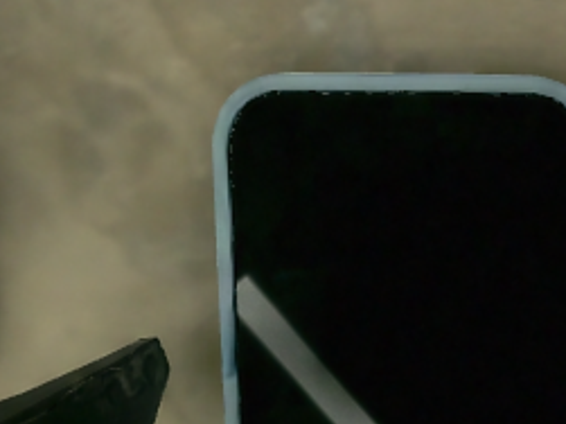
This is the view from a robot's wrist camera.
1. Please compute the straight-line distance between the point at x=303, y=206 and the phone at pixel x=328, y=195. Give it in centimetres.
0.5 cm
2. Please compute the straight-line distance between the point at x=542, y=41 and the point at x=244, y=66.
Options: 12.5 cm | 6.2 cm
6.2 cm
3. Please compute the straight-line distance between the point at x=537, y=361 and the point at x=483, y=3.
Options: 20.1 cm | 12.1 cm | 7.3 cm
7.3 cm
